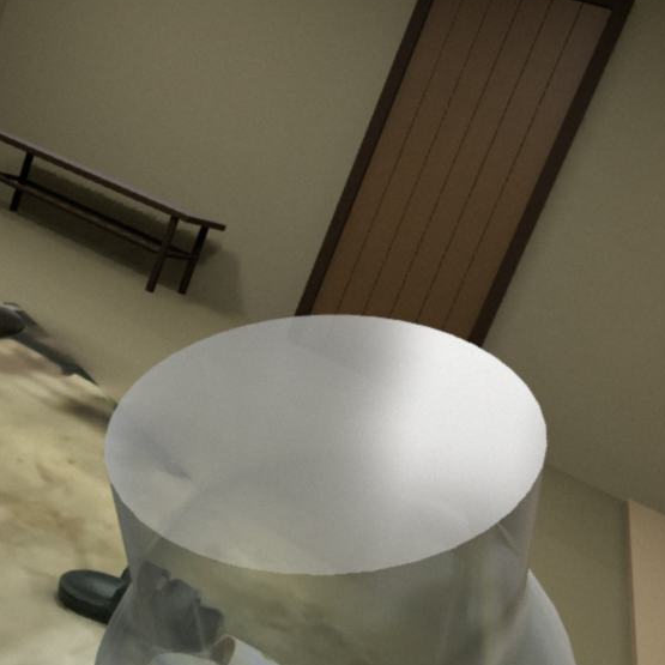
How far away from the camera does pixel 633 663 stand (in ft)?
5.711

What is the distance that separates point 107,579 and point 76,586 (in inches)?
2.45

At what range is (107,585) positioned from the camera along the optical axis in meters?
1.198

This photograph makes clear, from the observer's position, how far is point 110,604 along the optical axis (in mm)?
1137

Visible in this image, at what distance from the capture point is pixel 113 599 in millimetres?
1136

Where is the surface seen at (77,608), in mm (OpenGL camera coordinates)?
(-404, -440, -1138)

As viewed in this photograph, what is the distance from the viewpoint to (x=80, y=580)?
3.876ft

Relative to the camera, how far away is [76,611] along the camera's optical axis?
1139 millimetres

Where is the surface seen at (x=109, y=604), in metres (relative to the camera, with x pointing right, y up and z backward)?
(-0.352, -0.434, -1.137)

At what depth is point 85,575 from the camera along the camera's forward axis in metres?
1.198

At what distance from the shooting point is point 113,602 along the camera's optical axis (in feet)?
3.729

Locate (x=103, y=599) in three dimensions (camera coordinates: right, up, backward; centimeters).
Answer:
(-36.8, -43.4, -115.8)

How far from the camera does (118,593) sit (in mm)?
1137
